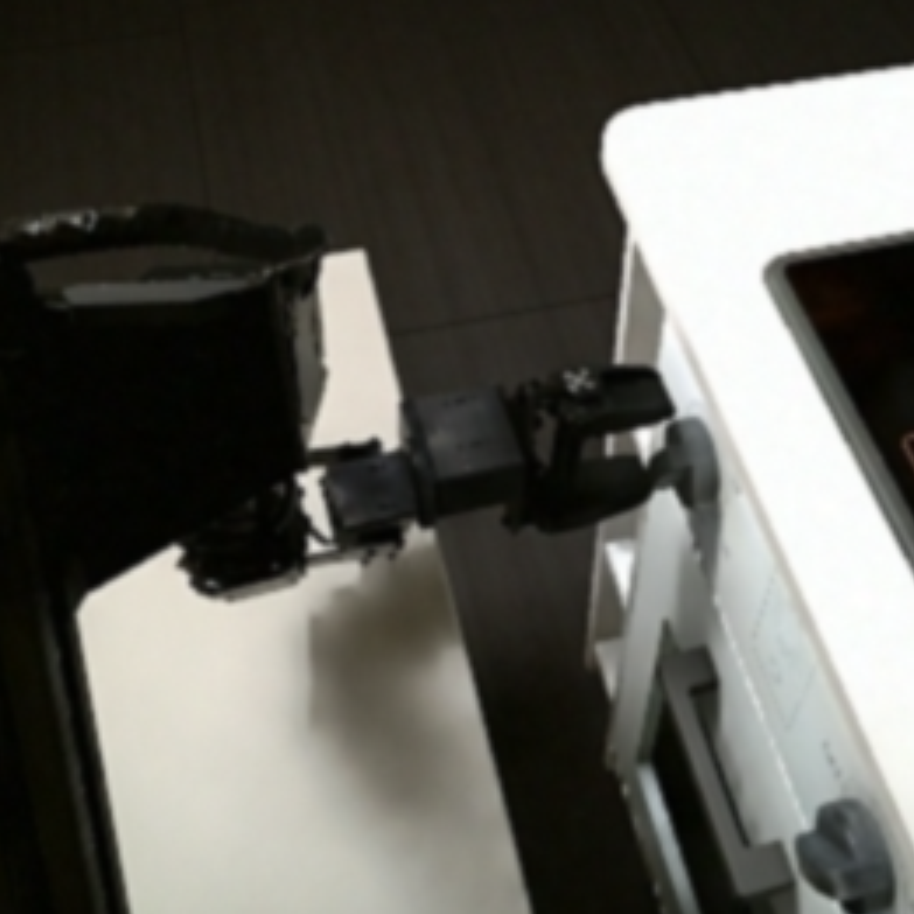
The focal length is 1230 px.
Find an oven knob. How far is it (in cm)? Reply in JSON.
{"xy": [842, 845], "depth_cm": 43.4}
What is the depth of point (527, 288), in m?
1.279
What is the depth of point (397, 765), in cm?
51.1
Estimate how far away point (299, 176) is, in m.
1.367
